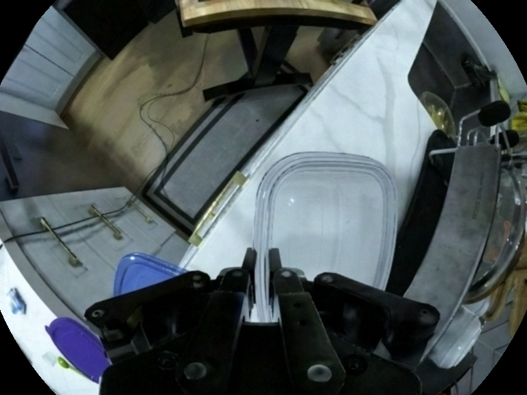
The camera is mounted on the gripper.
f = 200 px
How far does the drying rack at column 449, row 215 sit from the gripper fingertips? In millimetres, please.

The Euclidean distance from the gripper fingertips to the drying rack at column 449, row 215 is 196 millimetres.

